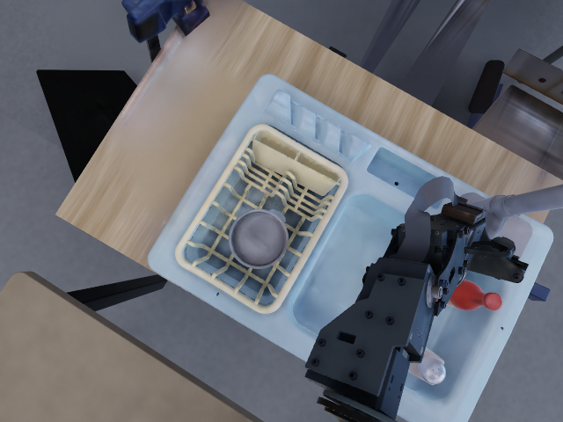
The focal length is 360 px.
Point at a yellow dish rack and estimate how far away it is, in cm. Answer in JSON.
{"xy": [303, 168], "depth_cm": 41.3}
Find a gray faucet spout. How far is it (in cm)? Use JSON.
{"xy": [521, 206], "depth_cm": 32.6}
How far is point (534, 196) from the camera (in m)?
0.31
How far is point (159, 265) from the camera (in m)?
0.40
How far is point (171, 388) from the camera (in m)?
0.49
